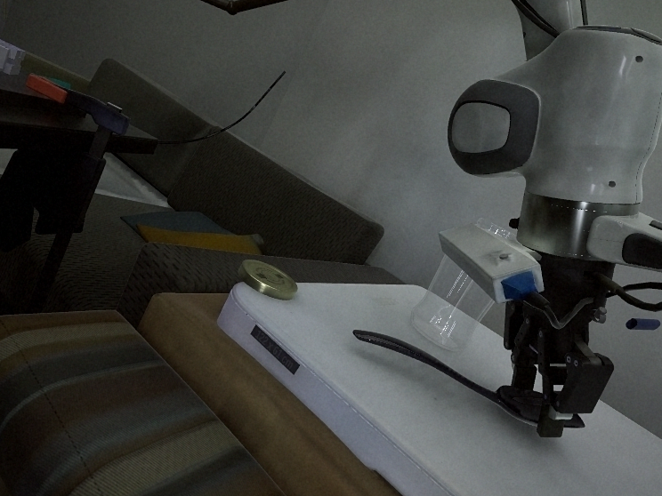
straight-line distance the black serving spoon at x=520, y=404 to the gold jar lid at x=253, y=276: 306 millimeters
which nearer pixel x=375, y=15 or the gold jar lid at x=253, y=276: the gold jar lid at x=253, y=276
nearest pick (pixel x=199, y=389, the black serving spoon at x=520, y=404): pixel x=199, y=389
